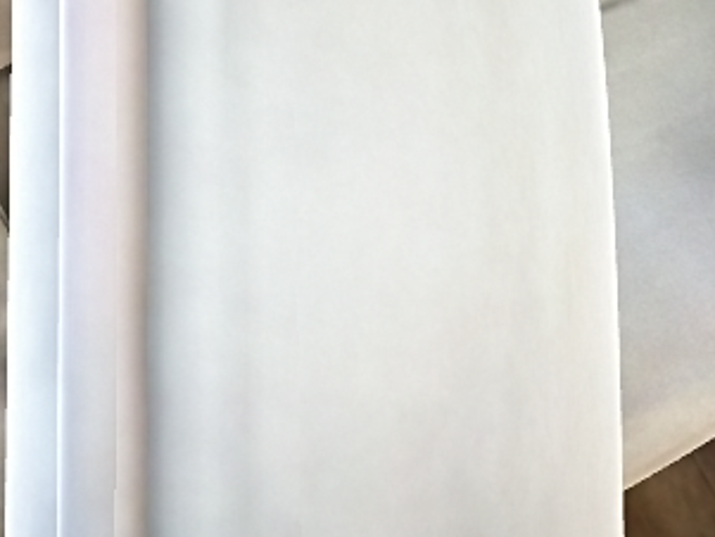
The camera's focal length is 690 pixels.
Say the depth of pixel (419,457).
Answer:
About 65 mm
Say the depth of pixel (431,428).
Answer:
About 67 mm
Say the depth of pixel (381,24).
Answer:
About 67 mm
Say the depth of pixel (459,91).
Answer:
About 75 mm
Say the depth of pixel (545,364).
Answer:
About 87 mm
